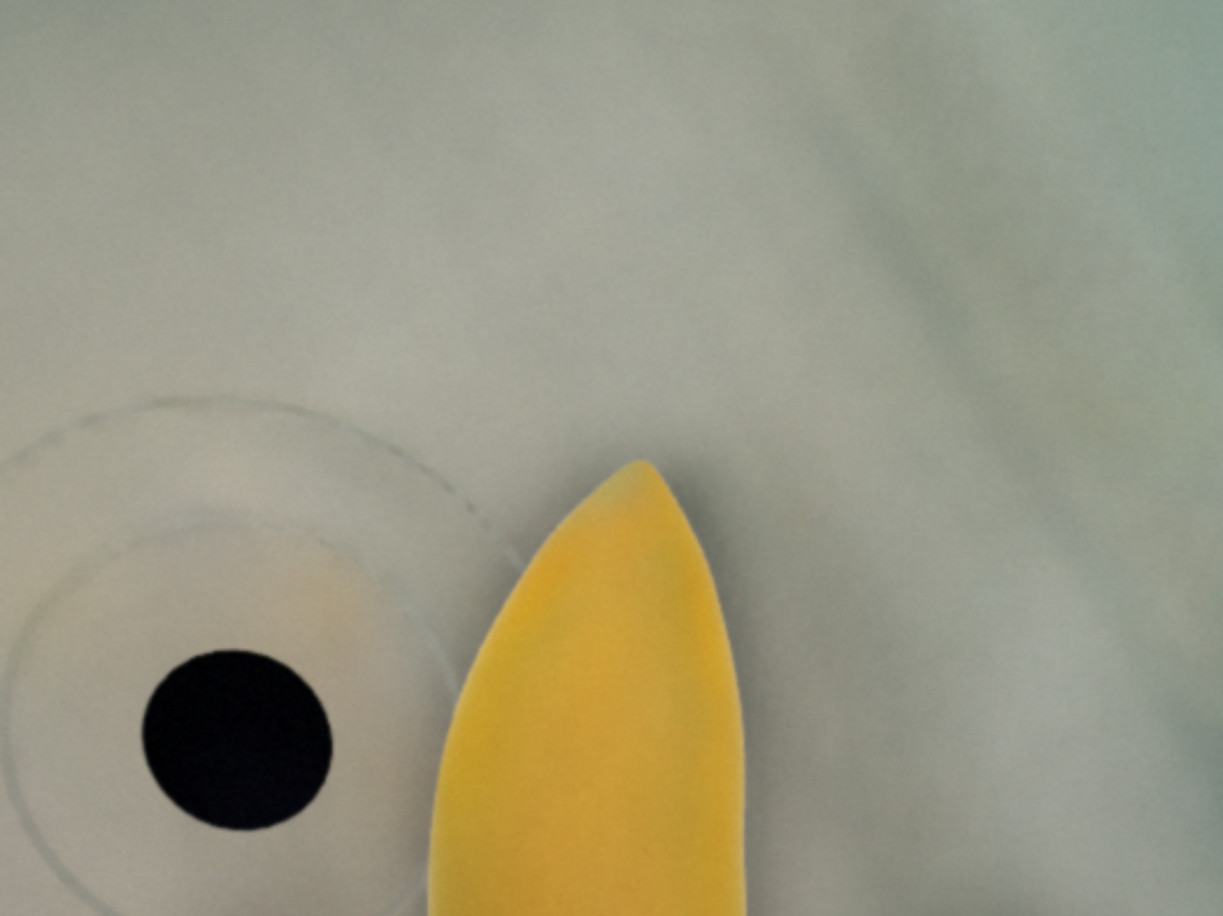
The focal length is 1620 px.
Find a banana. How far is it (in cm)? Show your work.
Position in the image: (552, 798)
Edges: (428, 864), (743, 852)
Apparent size = √((743 − 428)² + (864 − 852)²) = 315 px
True size ≈ 2.6 cm
Distance from the camera = focal length × true size / apparent size = 1620 × 2.6 / 315 = 13.4 cm
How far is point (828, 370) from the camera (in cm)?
14.8
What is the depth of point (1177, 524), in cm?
15.1
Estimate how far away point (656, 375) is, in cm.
14.8
